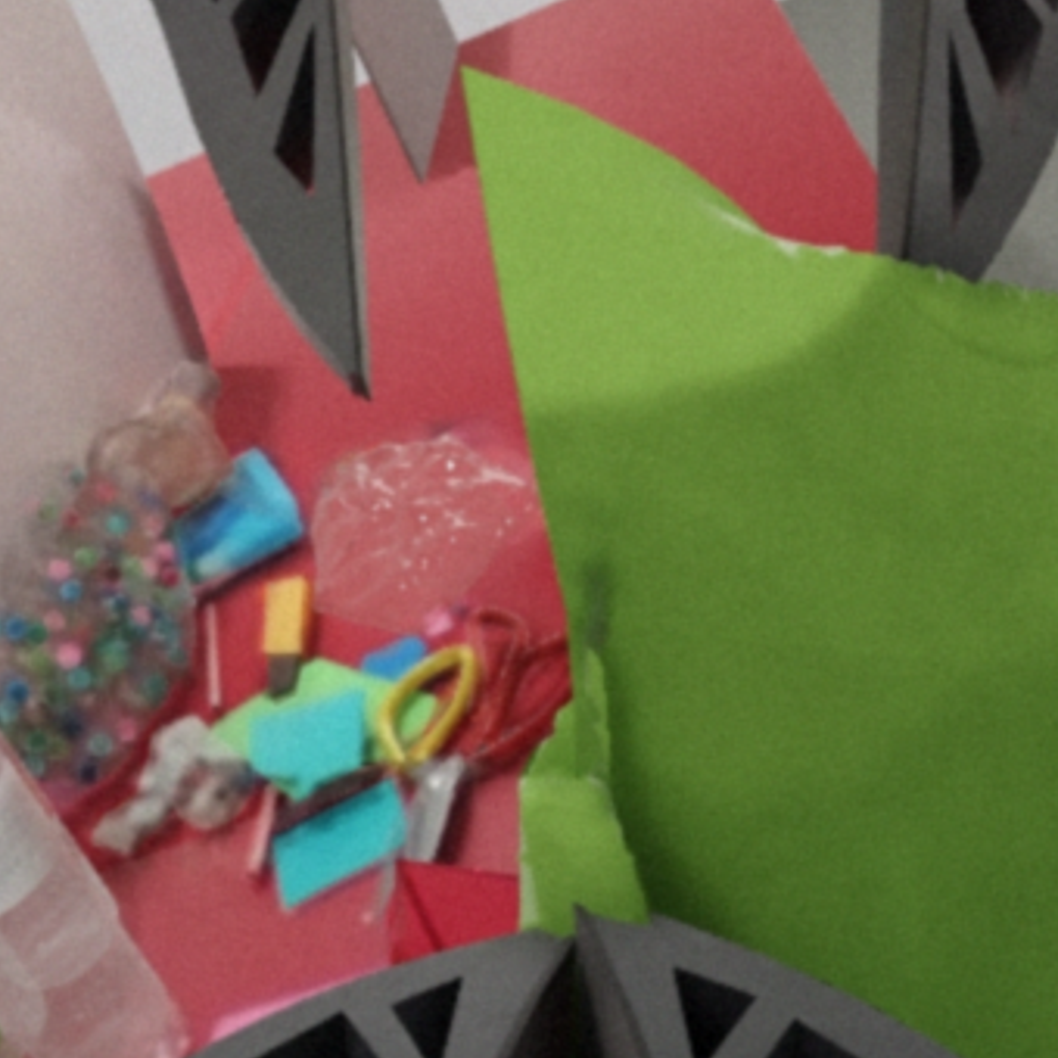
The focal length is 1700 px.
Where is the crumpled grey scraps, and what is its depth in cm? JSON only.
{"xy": [172, 742], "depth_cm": 99.1}
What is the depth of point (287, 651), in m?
1.029
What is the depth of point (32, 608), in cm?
107.4
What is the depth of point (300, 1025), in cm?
9.6
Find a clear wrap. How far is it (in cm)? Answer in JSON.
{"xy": [415, 499], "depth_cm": 112.8}
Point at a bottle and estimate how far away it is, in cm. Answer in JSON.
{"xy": [14, 879], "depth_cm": 71.0}
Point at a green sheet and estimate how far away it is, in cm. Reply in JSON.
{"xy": [760, 611], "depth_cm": 14.1}
